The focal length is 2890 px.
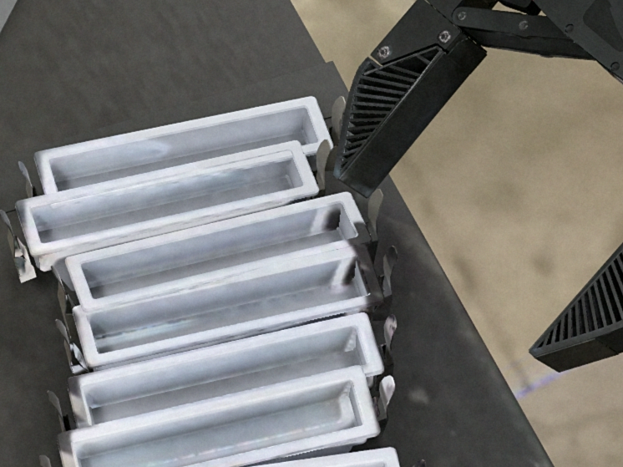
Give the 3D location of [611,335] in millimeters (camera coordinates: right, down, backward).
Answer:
(107, 36, -1027)

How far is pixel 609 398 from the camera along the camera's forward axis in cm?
249.2

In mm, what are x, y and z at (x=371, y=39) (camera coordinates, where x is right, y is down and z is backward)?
(57, -185, -2762)

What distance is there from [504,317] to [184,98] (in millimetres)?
1141

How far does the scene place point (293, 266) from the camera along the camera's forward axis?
131.0cm

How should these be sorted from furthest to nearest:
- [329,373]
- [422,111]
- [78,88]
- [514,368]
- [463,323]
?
[514,368] > [78,88] > [463,323] > [329,373] > [422,111]

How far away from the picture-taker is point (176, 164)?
4.500 feet

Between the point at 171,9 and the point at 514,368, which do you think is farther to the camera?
the point at 514,368

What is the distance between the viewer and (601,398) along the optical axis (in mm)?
2491

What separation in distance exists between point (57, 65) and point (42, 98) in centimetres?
2.3

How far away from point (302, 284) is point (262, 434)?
83 mm

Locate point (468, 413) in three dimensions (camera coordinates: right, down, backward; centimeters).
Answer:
(7.2, 8.2, -131.8)

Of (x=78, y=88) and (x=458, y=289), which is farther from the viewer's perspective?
(x=458, y=289)

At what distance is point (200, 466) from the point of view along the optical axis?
49.01 inches

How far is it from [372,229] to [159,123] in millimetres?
143

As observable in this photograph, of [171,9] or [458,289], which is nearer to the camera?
[171,9]

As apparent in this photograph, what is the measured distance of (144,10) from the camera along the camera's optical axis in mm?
1478

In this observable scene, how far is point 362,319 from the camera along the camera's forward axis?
128.9 centimetres

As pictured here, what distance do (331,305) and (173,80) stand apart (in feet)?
0.660

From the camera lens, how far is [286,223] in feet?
4.383

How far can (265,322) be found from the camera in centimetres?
129.1

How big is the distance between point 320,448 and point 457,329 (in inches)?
4.98

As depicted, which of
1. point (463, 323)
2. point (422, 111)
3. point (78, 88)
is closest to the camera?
point (422, 111)
